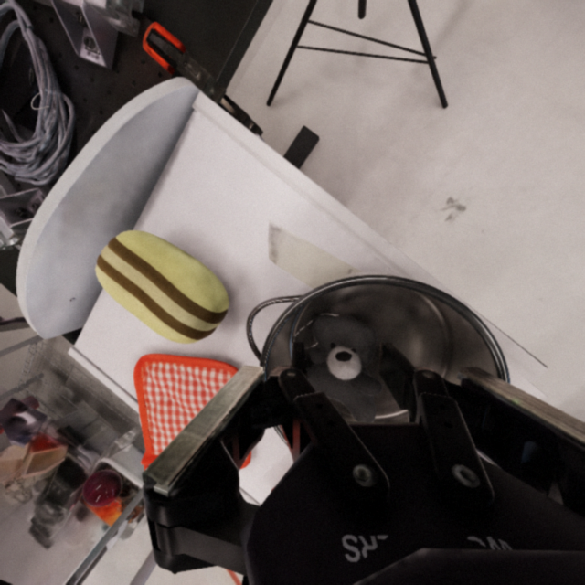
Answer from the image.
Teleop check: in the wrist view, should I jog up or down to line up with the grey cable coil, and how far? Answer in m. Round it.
Measured in the wrist cam image, the grey cable coil's vertical distance from the end effector's aim line is 0.22 m up.
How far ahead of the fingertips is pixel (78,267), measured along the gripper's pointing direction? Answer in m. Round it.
Counting only the direction the gripper points, pixel (78,267) is ahead of the jaw tips by 0.05 m.
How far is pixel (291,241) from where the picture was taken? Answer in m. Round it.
Pixel (291,241) has a depth from the camera of 0.18 m.
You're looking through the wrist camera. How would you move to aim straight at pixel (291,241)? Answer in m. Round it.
For a straight-on approach to pixel (291,241), shift the end effector 0.03 m left and 0.07 m up.
